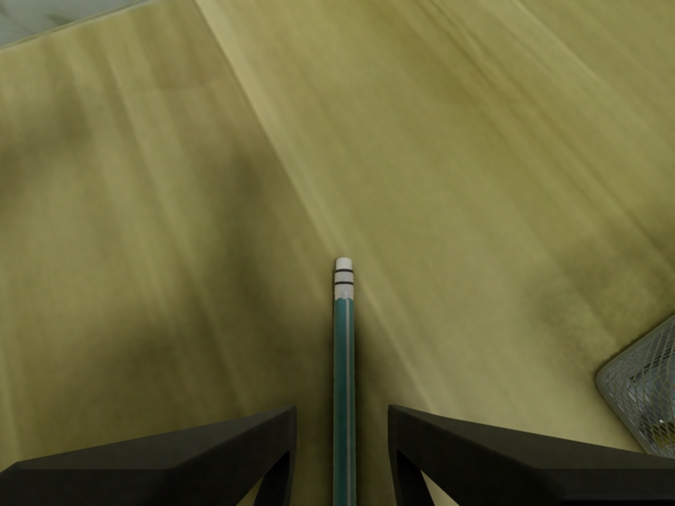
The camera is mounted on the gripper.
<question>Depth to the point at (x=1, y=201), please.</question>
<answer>147 millimetres</answer>
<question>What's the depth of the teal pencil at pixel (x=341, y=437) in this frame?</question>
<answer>110 millimetres</answer>
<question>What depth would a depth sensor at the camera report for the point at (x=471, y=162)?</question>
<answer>153 millimetres</answer>
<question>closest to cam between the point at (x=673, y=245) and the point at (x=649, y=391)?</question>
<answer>the point at (x=649, y=391)</answer>
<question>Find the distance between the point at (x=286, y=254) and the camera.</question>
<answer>138 millimetres</answer>
